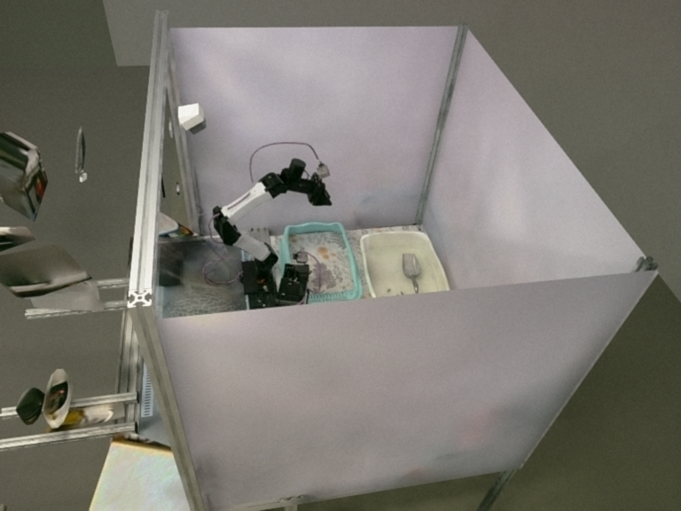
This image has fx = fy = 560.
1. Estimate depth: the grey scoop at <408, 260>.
Roughly 2.50 meters.
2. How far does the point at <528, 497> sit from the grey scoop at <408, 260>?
About 1.23 meters.
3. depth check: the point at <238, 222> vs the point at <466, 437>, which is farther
The point at <238, 222> is further.
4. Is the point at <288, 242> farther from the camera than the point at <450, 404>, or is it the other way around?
Looks like the point at <288, 242>.
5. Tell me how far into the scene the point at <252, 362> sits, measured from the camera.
1.20 meters or so.
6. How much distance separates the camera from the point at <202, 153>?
Roughly 2.26 meters.
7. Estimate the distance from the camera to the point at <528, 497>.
I'd estimate 2.58 meters.
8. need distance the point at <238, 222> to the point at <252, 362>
About 1.43 meters.
